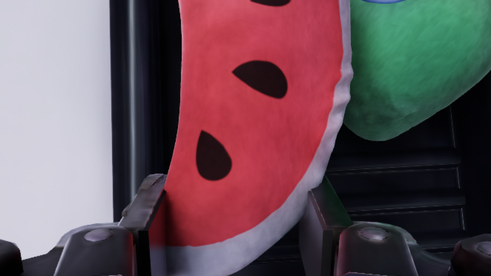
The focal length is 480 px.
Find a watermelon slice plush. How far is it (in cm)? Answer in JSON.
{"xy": [225, 192], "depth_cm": 10.9}
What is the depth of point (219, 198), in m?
0.109
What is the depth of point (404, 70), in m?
0.145
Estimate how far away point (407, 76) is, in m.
0.145
